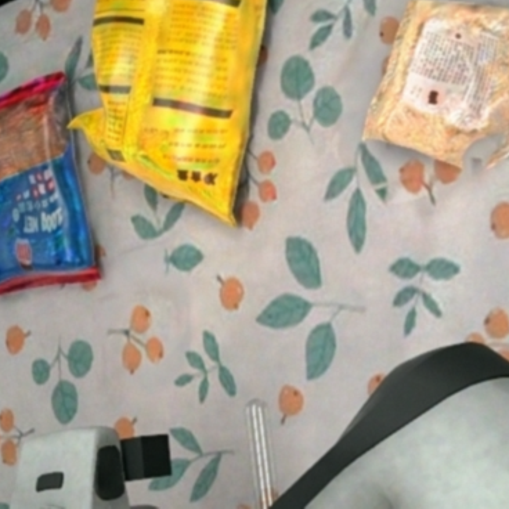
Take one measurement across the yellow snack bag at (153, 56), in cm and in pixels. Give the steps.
Actual size ≈ 13.5 cm
Edges: (92, 47), (254, 73)
Size in pixels = √((254 − 92)² + (73 − 47)²) = 164 px
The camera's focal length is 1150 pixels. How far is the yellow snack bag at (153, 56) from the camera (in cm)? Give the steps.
Depth = focal length × actual size ÷ size in pixels = 1150 × 13.5 ÷ 164 = 94.7 cm
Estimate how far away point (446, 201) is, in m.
0.81
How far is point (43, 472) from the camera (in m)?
0.68
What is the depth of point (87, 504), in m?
0.65
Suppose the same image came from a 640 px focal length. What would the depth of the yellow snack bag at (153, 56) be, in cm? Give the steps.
Depth = focal length × actual size ÷ size in pixels = 640 × 13.5 ÷ 164 = 52.7 cm
